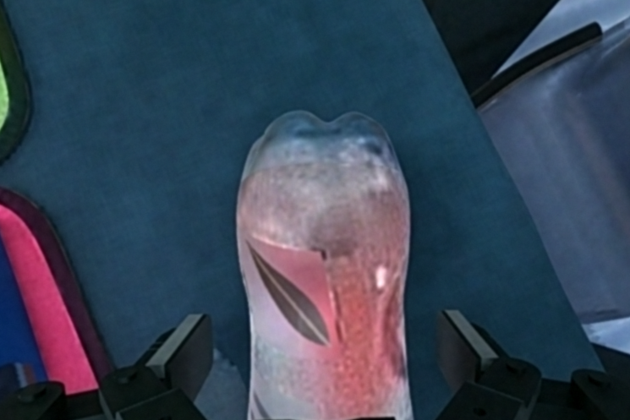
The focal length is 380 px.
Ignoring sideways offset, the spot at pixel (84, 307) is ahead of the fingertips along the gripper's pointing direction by 27 mm.
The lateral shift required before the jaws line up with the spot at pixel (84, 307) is 109 mm to the left.
